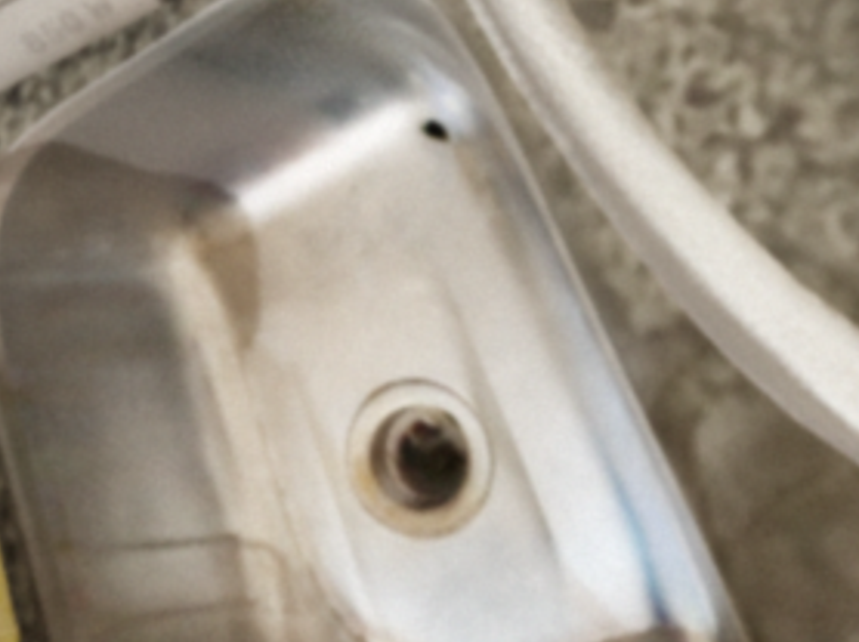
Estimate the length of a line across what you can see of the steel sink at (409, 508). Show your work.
Real size ≈ 32.2 cm
Endpoints: (40, 601), (664, 445)
Size in pixels = √((664 - 40)² + (601 - 445)²) = 643 px
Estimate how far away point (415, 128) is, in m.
0.49
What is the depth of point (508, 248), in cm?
46.5
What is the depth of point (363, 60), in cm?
45.2
